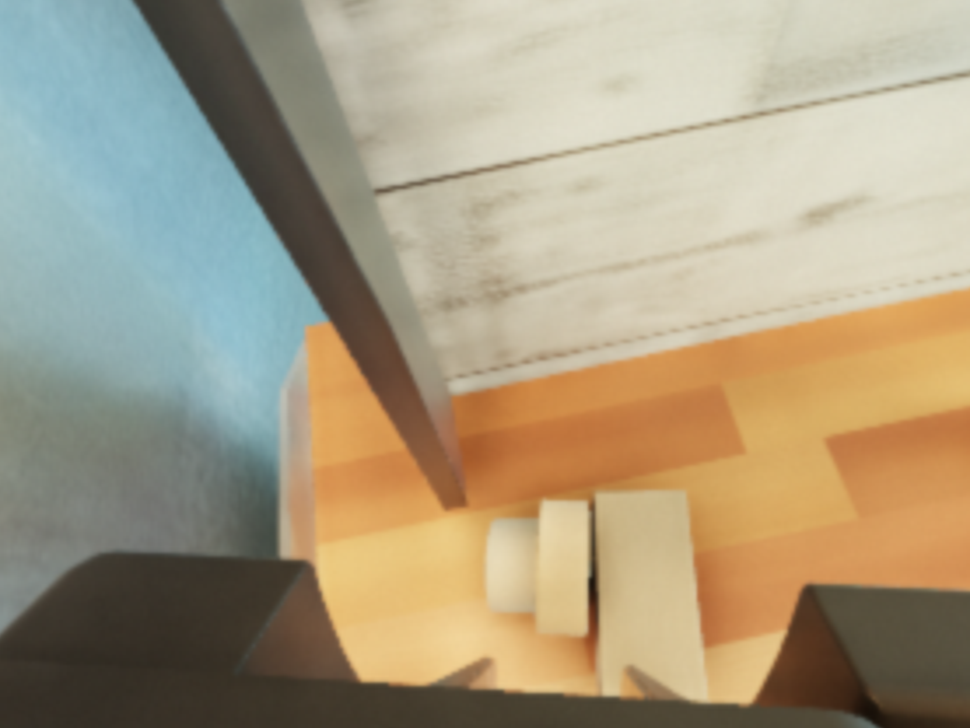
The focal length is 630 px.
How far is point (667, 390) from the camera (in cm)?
24.8
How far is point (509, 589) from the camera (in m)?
0.191
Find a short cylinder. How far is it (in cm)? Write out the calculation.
Position in the image: (502, 558)
Edge pixels: (508, 612), (512, 518)
Size in pixels = sqrt((512 - 508)^2 + (612 - 518)^2) = 94 px
True size ≈ 2.8 cm
Distance from the camera = focal length * true size / size in pixels = 630 * 2.8 / 94 = 18.8 cm
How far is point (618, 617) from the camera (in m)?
0.185
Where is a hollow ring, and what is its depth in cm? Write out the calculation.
Position in the image: (572, 523)
Edge pixels: (562, 501), (562, 633)
Size in pixels = 633 - 501 = 132 px
True size ≈ 3.8 cm
Distance from the camera = focal length * true size / size in pixels = 630 * 3.8 / 132 = 18.1 cm
